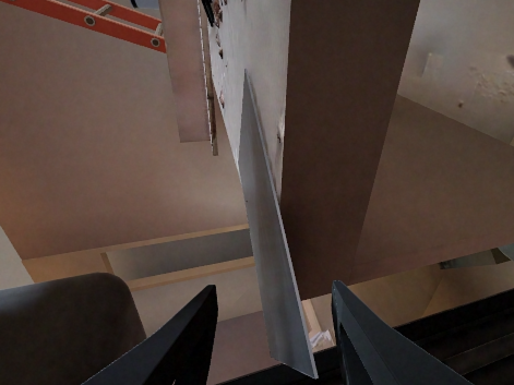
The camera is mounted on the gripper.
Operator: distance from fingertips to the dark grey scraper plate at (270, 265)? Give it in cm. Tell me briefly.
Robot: Around 2.0 cm to the dark grey scraper plate.
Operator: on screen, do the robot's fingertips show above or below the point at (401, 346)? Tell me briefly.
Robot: The robot's fingertips appear above the point at (401, 346) in the image.
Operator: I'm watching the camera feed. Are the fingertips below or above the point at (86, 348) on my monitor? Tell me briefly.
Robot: In the picture, the fingertips are above the point at (86, 348).
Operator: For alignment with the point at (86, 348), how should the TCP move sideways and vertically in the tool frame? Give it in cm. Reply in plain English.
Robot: 9.3 cm left and 4.5 cm down to line up with the point at (86, 348).
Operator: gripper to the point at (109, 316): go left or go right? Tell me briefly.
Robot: Easy: left.
